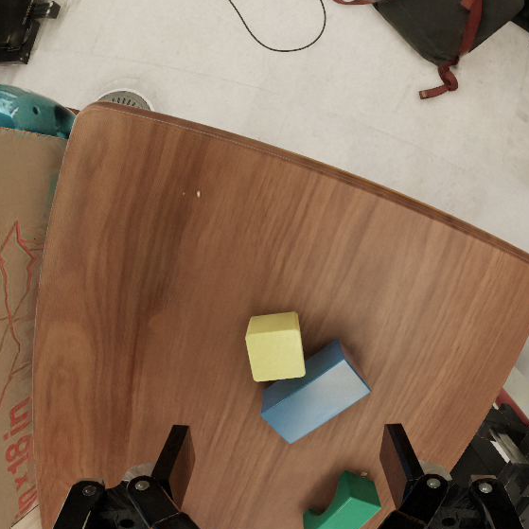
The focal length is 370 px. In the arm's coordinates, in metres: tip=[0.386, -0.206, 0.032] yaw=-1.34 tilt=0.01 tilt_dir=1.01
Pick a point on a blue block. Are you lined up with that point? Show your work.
Blue block: at (330, 395)
Where the gripper would land: (287, 366)
Error right in the image ≈ 0.024 m
Error up in the image ≈ -0.004 m
Image right, in the arm's axes = (cos(yaw), sin(yaw)) = (cos(-1.34), sin(-1.34)) = (0.229, -0.973)
Image up, in the arm's axes = (-sin(yaw), cos(yaw)) = (0.973, 0.229)
Move = error right · image right + error up · image up = 0.024 · (0.229, -0.973) + (-0.004) · (0.973, 0.229) = (0.002, -0.024) m
Target = tip + move = (0.386, -0.206) + (0.002, -0.024) = (0.388, -0.230) m
Distance to move = √(0.002² + (-0.024)²) = 0.024 m
Lined up (within 0.02 m)? 0.024 ≥ 0.02, so no
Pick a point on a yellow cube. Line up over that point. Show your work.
Yellow cube: at (274, 349)
Where the gripper would land: (287, 366)
Error right in the image ≈ -0.007 m
Error up in the image ≈ 0.025 m
Image right, in the arm's axes = (cos(yaw), sin(yaw)) = (cos(-1.34), sin(-1.34)) = (0.229, -0.973)
Image up, in the arm's axes = (-sin(yaw), cos(yaw)) = (0.973, 0.229)
Move = error right · image right + error up · image up = -0.007 · (0.229, -0.973) + 0.025 · (0.973, 0.229) = (0.023, 0.013) m
Target = tip + move = (0.386, -0.206) + (0.023, 0.013) = (0.409, -0.193) m
Distance to move = √(0.023² + 0.013²) = 0.026 m
Lined up already (within 0.02 m)? 0.026 ≥ 0.02, so no
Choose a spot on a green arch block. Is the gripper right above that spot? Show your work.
Green arch block: at (343, 517)
Where the gripper would land: (287, 366)
Error right in the image ≈ 0.040 m
Error up in the image ≈ -0.110 m
Image right, in the arm's axes = (cos(yaw), sin(yaw)) = (cos(-1.34), sin(-1.34)) = (0.229, -0.973)
Image up, in the arm's axes = (-sin(yaw), cos(yaw)) = (0.973, 0.229)
Move = error right · image right + error up · image up = 0.040 · (0.229, -0.973) + (-0.110) · (0.973, 0.229) = (-0.098, -0.064) m
Target = tip + move = (0.386, -0.206) + (-0.098, -0.064) = (0.288, -0.270) m
Distance to move = √((-0.098)² + (-0.064)²) = 0.117 m
Lined up (within 0.02 m)? 0.117 ≥ 0.02, so no
